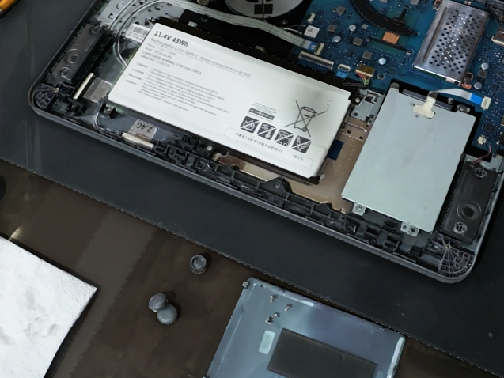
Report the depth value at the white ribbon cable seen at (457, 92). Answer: ~53.1 cm
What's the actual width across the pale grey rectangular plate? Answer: ~7.1 cm
